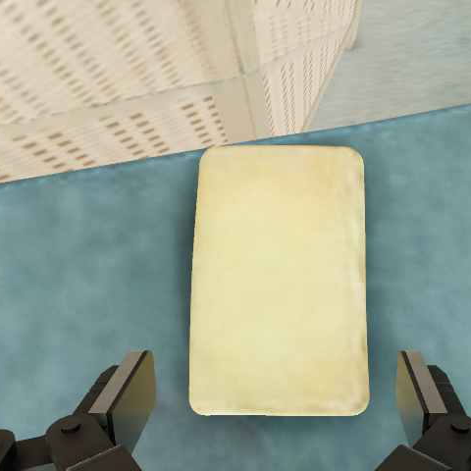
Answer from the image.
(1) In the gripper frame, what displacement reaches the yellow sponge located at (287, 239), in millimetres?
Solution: 3mm to the right, 38mm up, 32mm forward
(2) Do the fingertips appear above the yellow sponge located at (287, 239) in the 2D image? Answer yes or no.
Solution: no
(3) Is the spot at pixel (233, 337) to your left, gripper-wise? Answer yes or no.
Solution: yes
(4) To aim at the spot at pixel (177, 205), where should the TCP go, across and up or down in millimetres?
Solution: 51mm to the left, 42mm up
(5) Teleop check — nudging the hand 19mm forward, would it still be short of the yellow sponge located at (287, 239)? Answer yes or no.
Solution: yes
